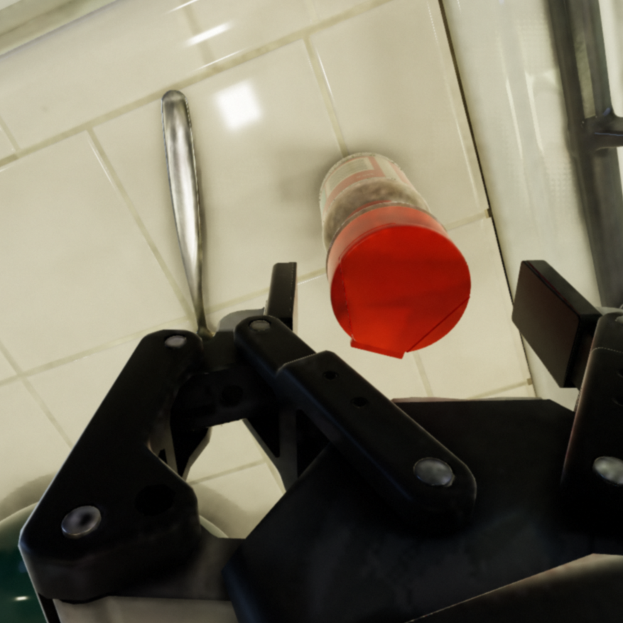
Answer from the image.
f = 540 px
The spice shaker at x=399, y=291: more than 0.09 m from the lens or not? Yes.
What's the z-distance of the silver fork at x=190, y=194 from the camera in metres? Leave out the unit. 0.261
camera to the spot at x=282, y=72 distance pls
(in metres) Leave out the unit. 0.243
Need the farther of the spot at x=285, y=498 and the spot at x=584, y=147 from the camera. spot at x=584, y=147
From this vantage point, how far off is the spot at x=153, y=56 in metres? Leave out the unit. 0.239
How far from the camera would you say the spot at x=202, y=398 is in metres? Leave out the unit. 0.119
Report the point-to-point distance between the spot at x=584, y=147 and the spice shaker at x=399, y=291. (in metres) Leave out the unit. 0.158
